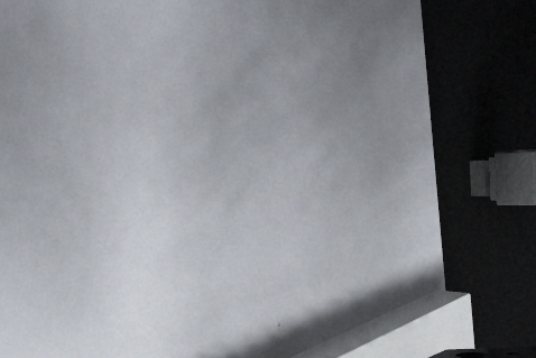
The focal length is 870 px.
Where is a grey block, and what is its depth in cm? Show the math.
Position in the image: (520, 184)
Opposite edges: (508, 150), (508, 205)
Size in pixels = 205 - 150 = 55 px
Actual size ≈ 2.1 cm
Distance from the camera = focal length × actual size / size in pixels = 870 × 2.1 / 55 = 33.2 cm
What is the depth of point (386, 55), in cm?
29.6
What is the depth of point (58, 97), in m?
0.207
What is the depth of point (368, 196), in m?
0.294
